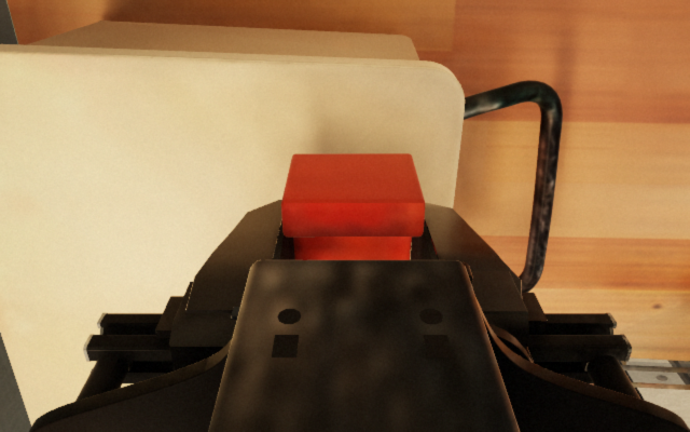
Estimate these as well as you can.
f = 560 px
the camera and point (665, 274) more than 16 inches apart?
Answer:
nope
Who is nearer to the camera, point (243, 214) or the drawer at (542, 206)?
Answer:
point (243, 214)
distance camera point (460, 126)
Roughly is fine. Say it as you would aloud.
Answer:
six inches
Which has more distance from the camera: point (399, 406) or point (349, 219)?
Answer:
point (349, 219)
Distance of point (396, 93) from the lens? Roughly is fine. Say it as you would aloud.
Answer:
six inches
What is the distance between the camera and point (250, 213)? Roughly is fine. Say it as you would aloud.
Answer:
five inches
